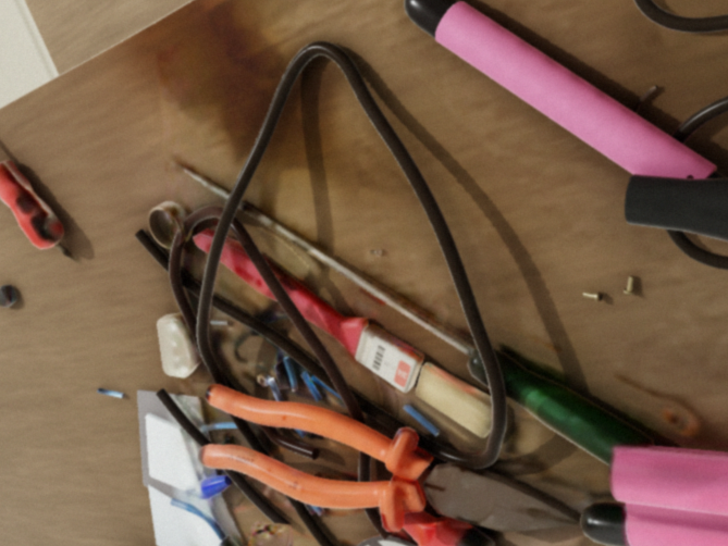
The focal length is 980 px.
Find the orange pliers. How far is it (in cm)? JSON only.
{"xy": [404, 497], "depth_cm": 48.9}
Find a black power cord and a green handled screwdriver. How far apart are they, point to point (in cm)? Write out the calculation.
Black power cord: pixel (470, 310), depth ~ 42.3 cm
Green handled screwdriver: pixel (562, 405), depth ~ 42.4 cm
Offset across the image ~ 5.7 cm
Depth offset = 42.4 - 42.3 = 0.1 cm
Total distance = sqrt(offset across the image**2 + depth offset**2) = sqrt(5.7**2 + 0.1**2) = 5.7 cm
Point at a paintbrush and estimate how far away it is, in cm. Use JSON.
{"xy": [361, 339], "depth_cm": 49.2}
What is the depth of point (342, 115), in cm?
46.0
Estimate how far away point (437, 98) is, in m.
0.425
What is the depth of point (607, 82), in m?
0.376
